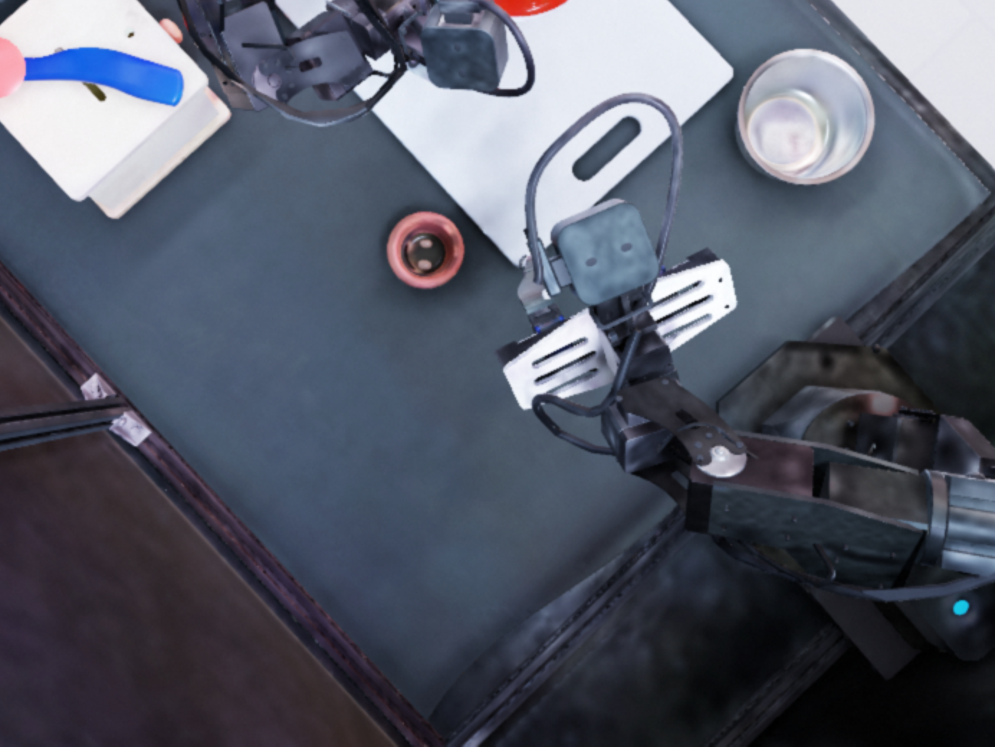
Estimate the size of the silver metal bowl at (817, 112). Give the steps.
Physical size ≈ 12.2 cm
Edge pixels: (739, 103), (874, 130)
Size in the image = √((874 − 739)² + (130 − 103)²) = 138 px
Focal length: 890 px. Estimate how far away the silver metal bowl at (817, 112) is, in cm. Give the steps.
Distance from the camera = focal length × physical size ÷ size in the image = 890 × 12.2 ÷ 138 = 78.7 cm
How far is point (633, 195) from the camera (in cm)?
83.9
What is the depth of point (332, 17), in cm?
57.2
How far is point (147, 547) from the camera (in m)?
0.663
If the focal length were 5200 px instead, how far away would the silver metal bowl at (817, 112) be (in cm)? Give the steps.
Distance from the camera = focal length × physical size ÷ size in the image = 5200 × 12.2 ÷ 138 = 459.7 cm
